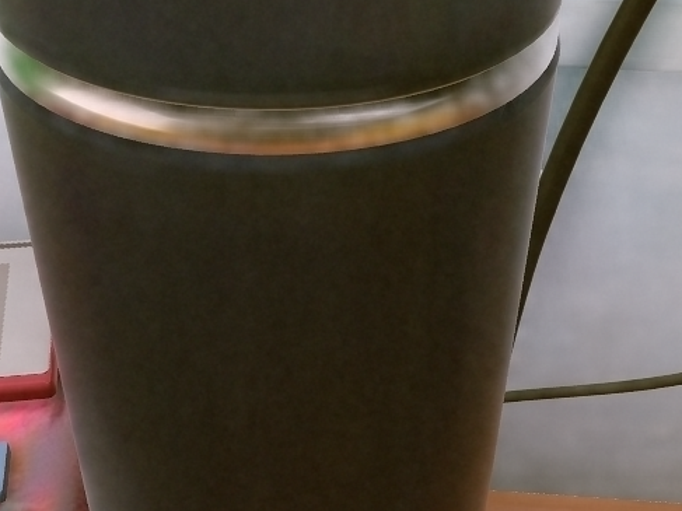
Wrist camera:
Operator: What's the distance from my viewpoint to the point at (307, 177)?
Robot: The depth is 9.3 centimeters.
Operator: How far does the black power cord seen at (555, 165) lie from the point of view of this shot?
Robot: Close to 21.0 centimeters.
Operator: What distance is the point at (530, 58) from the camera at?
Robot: 10.3 centimeters from the camera.
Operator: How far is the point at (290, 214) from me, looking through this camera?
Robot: Depth: 9.5 centimeters.
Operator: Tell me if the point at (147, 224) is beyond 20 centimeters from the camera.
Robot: No.
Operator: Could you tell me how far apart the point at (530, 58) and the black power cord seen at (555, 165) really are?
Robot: approx 11.1 centimeters
